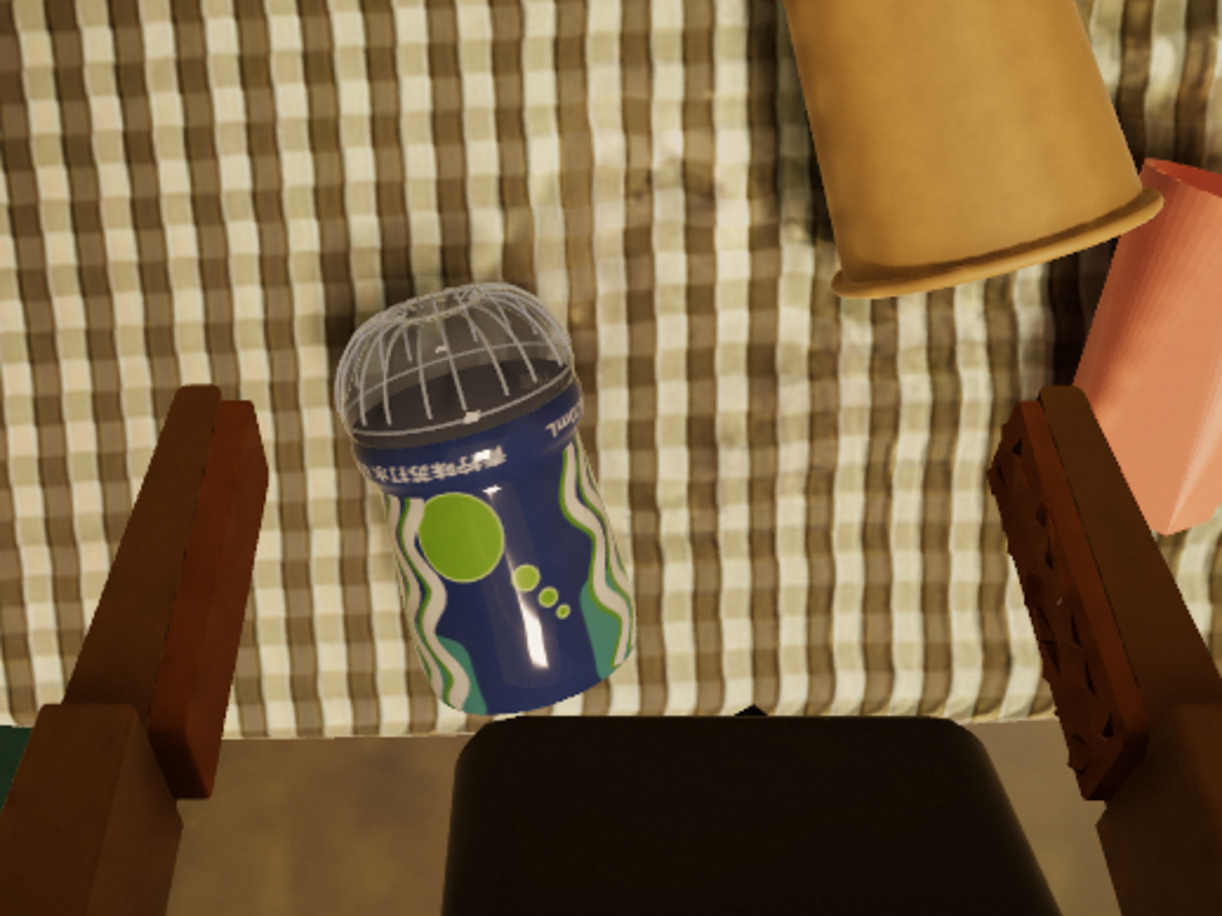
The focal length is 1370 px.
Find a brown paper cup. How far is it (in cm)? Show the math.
Location: (917, 133)
Edge pixels: (815, 147), (1094, 54)
Size in the image = √((1094 - 815)² + (147 - 54)²) = 294 px
Real size ≈ 7.5 cm
Distance = focal length × real size / size in the image = 1370 × 7.5 / 294 = 34.9 cm
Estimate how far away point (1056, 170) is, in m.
0.344
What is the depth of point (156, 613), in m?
0.114
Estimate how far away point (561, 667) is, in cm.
38.9
